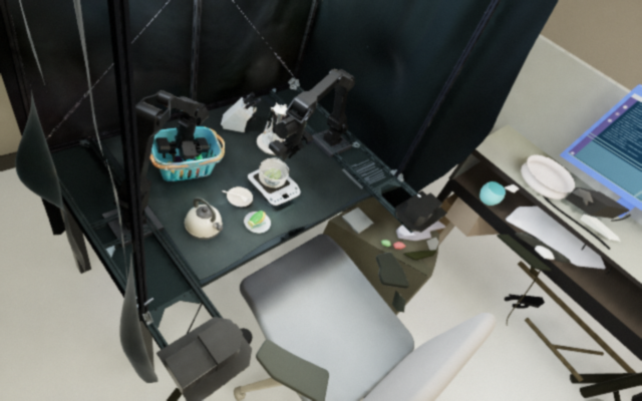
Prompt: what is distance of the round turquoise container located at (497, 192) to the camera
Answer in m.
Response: ~1.99 m

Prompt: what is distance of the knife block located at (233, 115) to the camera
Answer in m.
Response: ~1.76 m

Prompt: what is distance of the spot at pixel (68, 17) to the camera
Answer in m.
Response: ~1.24 m

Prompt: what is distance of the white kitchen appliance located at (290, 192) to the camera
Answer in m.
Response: ~1.64 m

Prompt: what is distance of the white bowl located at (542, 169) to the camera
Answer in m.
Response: ~1.88 m

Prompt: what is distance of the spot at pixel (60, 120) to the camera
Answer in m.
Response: ~1.45 m

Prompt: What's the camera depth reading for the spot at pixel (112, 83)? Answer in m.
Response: ~1.48 m

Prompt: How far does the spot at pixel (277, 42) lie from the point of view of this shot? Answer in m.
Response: ~1.90 m

